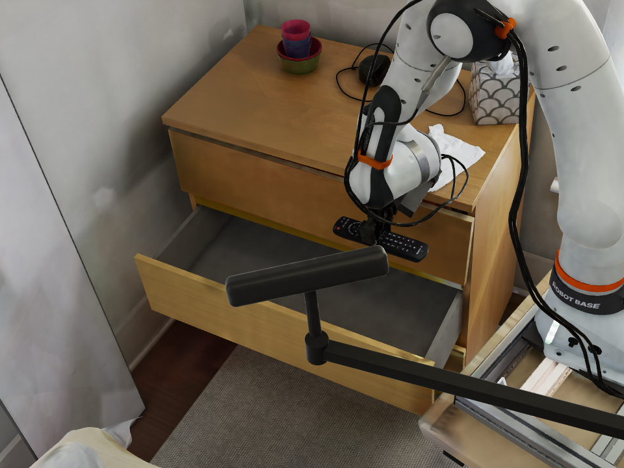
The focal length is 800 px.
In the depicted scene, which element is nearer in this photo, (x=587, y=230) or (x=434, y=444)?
(x=587, y=230)

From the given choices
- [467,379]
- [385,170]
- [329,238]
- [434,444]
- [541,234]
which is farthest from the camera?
[541,234]

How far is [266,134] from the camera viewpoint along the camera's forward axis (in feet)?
6.26

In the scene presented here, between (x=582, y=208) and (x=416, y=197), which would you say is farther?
(x=416, y=197)

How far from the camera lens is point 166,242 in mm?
2103

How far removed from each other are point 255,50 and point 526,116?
1191 millimetres

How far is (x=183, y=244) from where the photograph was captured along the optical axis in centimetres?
216.4

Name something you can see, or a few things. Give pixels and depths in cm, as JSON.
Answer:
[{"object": "black remote", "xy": [405, 247], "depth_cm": 169.5}]

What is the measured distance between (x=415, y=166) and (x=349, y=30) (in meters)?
0.86

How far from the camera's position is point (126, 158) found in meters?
2.06

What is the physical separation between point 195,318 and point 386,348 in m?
0.56

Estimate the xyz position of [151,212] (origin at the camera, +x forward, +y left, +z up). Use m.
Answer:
(2.238, 0.450, 0.061)

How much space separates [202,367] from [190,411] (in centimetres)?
16.0

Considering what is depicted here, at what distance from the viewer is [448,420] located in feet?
4.46

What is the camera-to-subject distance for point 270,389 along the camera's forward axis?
2.30 meters

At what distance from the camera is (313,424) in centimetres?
220.4

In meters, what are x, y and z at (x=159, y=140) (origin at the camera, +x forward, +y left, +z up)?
(2.160, 0.411, 0.252)

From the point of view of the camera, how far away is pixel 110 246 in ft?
6.96
